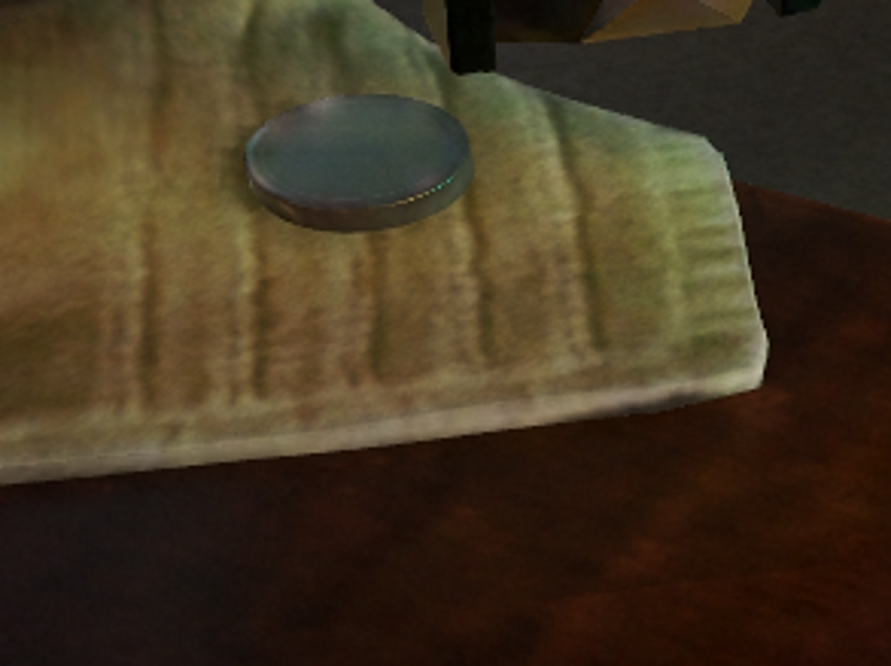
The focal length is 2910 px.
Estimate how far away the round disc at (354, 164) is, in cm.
54.4
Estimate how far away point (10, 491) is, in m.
0.484
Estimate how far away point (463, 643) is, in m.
0.452
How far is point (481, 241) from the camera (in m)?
0.538
